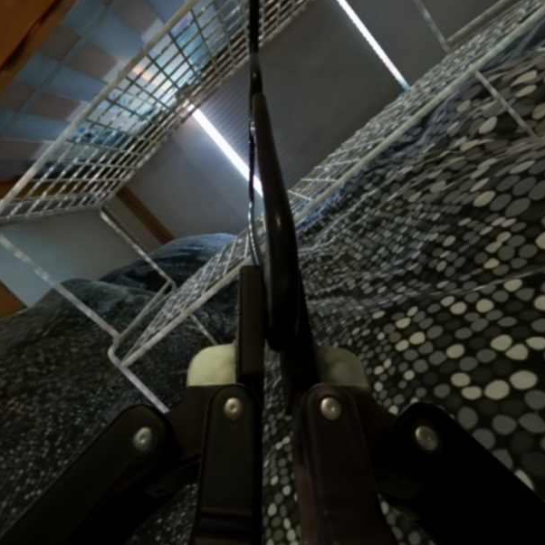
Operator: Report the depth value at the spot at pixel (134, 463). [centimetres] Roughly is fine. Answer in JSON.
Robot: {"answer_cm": 7}
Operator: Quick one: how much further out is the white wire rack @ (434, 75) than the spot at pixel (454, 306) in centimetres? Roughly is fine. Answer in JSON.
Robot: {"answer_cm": 10}
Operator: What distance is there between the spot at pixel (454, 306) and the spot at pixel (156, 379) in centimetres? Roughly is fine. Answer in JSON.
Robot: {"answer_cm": 40}
